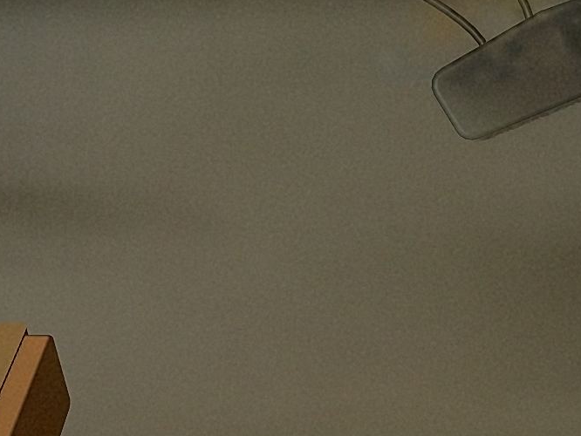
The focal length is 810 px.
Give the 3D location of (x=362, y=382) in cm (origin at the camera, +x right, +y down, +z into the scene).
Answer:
(5.1, 11.6, 56.9)

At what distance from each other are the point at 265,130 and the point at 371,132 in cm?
7.2

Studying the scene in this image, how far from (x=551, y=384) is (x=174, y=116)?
322mm

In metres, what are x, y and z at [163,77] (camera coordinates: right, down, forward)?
(-0.086, -0.096, 0.561)

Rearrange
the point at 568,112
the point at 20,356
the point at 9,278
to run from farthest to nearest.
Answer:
the point at 9,278 > the point at 568,112 > the point at 20,356

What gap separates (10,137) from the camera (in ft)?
1.880

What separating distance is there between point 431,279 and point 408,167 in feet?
0.259

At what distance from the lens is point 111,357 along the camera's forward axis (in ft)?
1.906

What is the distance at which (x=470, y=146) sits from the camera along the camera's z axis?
0.549 m

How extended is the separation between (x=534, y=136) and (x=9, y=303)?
1.262ft

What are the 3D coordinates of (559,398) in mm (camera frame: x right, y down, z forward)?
(189, 127, 559)

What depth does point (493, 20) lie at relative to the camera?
1.776 ft

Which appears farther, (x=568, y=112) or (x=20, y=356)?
(x=568, y=112)

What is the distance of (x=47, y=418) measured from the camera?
94 millimetres

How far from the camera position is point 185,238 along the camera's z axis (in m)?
0.570

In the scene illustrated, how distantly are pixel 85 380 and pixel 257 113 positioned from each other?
226 millimetres

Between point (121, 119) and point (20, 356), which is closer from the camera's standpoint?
point (20, 356)

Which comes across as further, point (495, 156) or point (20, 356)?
point (495, 156)

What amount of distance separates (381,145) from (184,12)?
6.32 inches

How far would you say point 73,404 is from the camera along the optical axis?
586 millimetres

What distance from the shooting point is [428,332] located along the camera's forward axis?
1.844 ft

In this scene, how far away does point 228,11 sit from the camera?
55.4cm

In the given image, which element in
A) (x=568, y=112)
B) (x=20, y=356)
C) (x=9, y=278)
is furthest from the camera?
(x=9, y=278)
